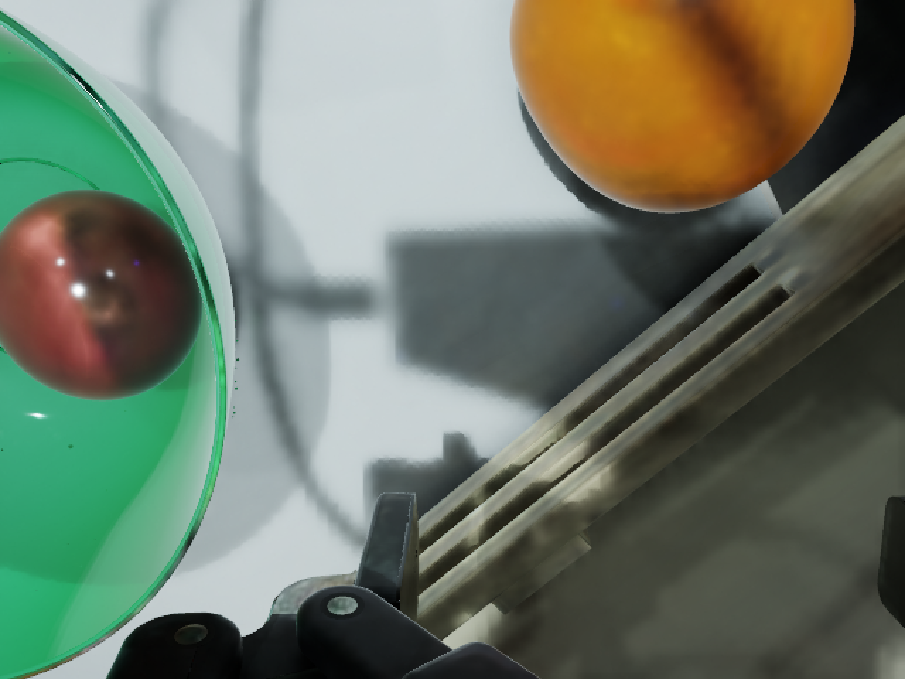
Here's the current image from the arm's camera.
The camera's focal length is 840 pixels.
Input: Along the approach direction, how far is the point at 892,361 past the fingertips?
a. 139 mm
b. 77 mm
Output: b.
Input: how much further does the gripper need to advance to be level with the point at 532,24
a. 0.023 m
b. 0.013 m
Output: a.
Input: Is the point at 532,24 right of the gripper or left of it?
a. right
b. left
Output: b.
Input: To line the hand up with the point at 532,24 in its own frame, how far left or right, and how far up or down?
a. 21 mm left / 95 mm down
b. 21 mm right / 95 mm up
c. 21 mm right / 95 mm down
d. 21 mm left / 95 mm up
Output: d.
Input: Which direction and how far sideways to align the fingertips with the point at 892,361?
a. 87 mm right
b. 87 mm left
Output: a.
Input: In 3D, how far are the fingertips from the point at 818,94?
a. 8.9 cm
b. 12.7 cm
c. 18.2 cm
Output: a.
